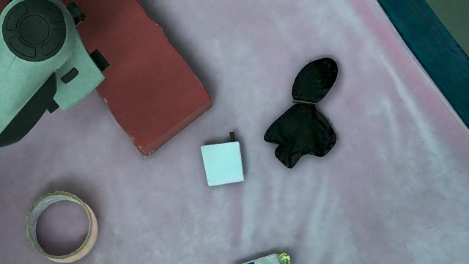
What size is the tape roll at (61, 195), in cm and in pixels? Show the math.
Real span ~ 9.7 cm
Edge pixels: (35, 201), (87, 253)
Span in the image = sqrt((87 - 35)**2 + (253 - 201)**2) = 74 px
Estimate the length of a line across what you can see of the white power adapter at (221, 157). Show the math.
Real span ~ 5.3 cm
Edge pixels: (219, 143), (226, 183)
Span in the image = sqrt((226 - 219)**2 + (183 - 143)**2) = 41 px
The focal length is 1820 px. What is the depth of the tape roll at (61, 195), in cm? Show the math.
Distance from the camera = focal length * real span / span in the image = 1820 * 9.7 / 74 = 238.6 cm
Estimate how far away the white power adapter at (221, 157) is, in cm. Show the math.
Distance from the camera = focal length * real span / span in the image = 1820 * 5.3 / 41 = 235.3 cm
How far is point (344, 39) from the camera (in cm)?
243.7
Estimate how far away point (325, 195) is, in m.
2.407
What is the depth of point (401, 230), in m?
2.395
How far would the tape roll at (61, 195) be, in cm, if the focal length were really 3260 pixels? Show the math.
Distance from the camera = focal length * real span / span in the image = 3260 * 9.7 / 74 = 427.3 cm
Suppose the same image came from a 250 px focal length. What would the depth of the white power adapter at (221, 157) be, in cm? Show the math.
Distance from the camera = focal length * real span / span in the image = 250 * 5.3 / 41 = 32.3 cm
